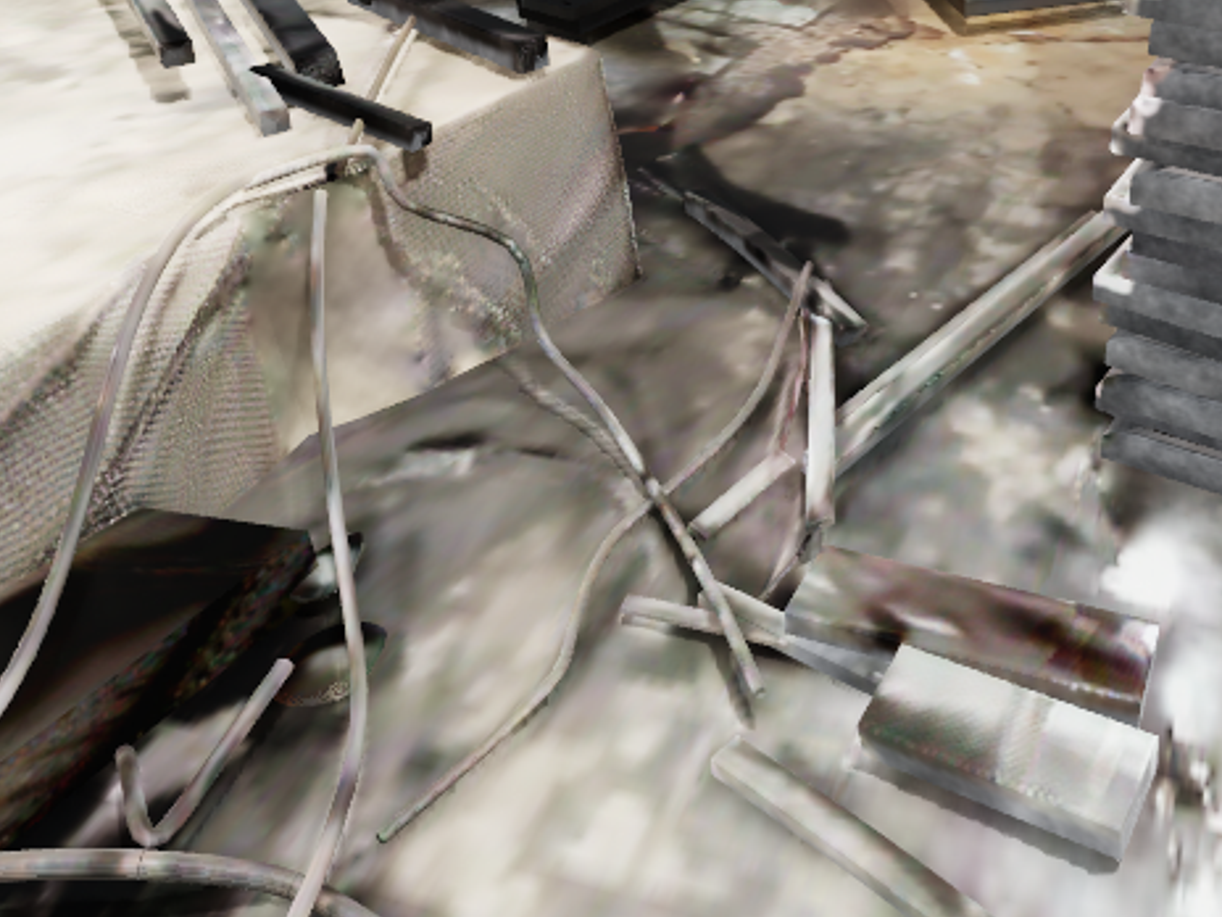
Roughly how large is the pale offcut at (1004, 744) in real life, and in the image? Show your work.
Actual size ≈ 11.3 cm
Opposite edges: (874, 692), (1145, 801)
Size in the image = √((1145 - 874)² + (801 - 692)²) = 292 px
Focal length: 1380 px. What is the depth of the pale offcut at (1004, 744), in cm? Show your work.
Depth = focal length · actual size / size in the image = 1380 · 11.3 / 292 = 53.4 cm
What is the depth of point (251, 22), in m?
0.913
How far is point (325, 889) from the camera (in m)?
0.524
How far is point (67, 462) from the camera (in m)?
0.637
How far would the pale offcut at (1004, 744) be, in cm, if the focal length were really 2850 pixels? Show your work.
Depth = focal length · actual size / size in the image = 2850 · 11.3 / 292 = 110.3 cm
